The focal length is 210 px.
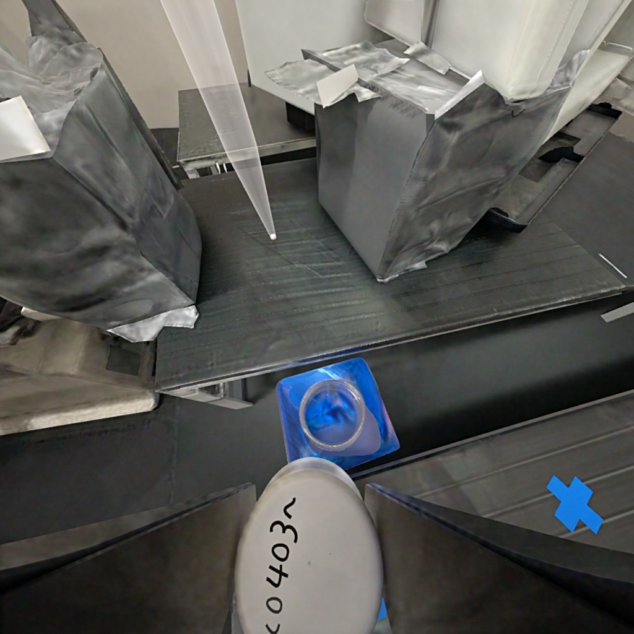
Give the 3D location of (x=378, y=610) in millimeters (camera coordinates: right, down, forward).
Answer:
(15, 70, 51)

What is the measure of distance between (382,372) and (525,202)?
0.235 metres

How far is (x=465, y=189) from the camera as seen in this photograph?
0.130m

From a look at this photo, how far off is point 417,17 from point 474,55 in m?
0.053

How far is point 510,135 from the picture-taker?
0.111 meters

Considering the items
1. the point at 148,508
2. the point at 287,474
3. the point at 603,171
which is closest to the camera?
the point at 287,474

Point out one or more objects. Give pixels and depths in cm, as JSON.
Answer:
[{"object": "blue bottle", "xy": [311, 415], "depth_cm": 15.7}, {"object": "white bottle cap", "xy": [315, 512], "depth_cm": 5.9}]

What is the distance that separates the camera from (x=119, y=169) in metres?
0.114

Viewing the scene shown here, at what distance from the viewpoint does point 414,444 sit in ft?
0.849

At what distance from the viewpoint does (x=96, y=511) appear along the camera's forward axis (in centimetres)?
23.5

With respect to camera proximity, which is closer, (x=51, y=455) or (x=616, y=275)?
(x=616, y=275)

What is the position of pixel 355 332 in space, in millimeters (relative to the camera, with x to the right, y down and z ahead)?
(29, 12, 164)

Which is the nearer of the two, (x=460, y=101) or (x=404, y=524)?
(x=404, y=524)

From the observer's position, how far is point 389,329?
16.4 cm

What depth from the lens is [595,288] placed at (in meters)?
0.179

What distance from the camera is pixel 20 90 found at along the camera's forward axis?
93 mm

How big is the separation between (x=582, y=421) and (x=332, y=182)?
0.243m

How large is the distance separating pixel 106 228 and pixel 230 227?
124 millimetres
